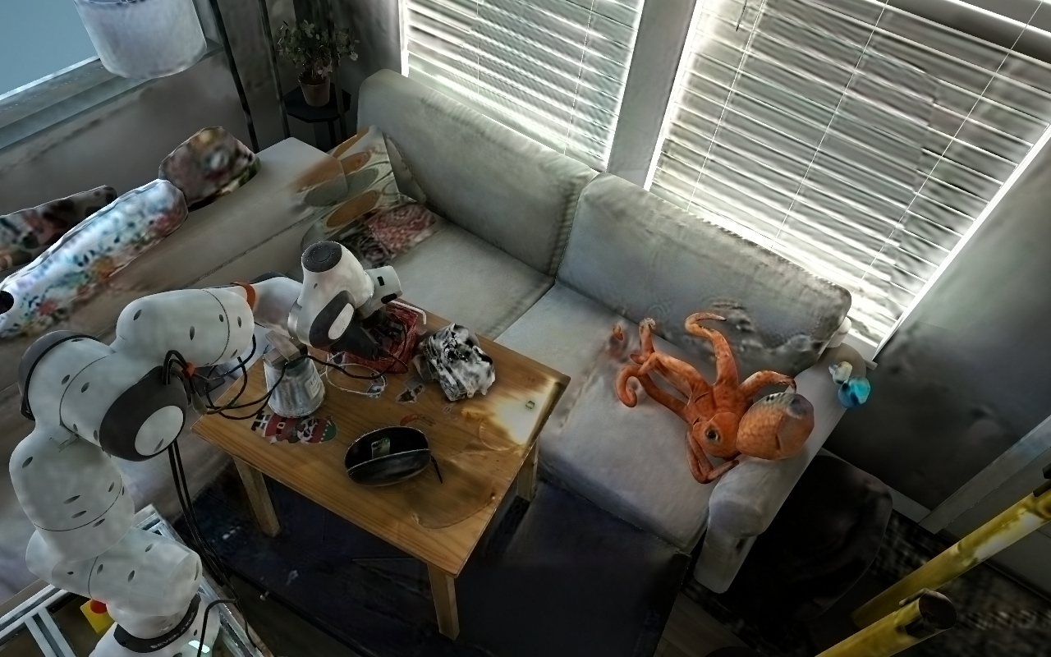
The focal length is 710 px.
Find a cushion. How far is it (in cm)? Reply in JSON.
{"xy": [370, 170], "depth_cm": 246.3}
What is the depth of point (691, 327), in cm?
207.3
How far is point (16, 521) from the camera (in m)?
1.819
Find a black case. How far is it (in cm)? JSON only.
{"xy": [404, 446], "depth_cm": 140.8}
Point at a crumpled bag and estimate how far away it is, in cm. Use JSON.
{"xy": [464, 367], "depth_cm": 147.1}
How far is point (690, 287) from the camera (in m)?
2.189
